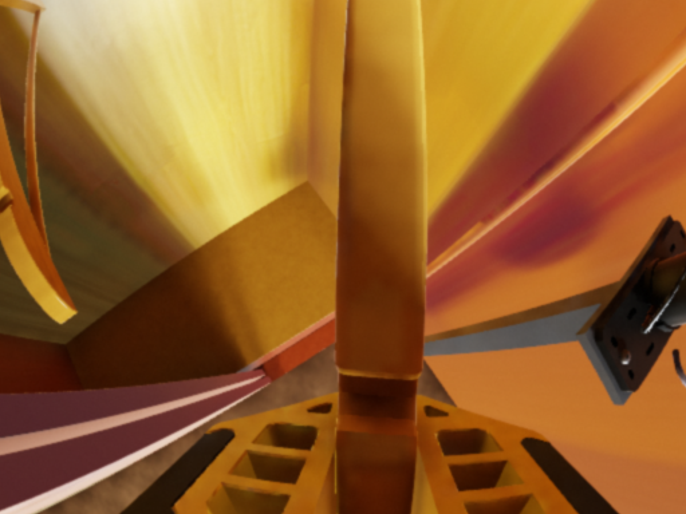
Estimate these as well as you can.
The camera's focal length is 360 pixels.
Measured from the camera, the farther of the dark red striped panel seen at column 50, row 471 and the yellow brown wooden hanger seen at column 377, row 180 is the dark red striped panel.
Measured from the camera, the farther of the spot at column 166, row 284 and the spot at column 288, row 438 is the spot at column 166, row 284.
Measured from the camera, the farther of the spot at column 607, row 332 and the spot at column 39, row 271 is the spot at column 607, row 332.
Measured from the camera, the farther of the spot at column 71, row 474 and the spot at column 18, row 230 is the spot at column 71, row 474.
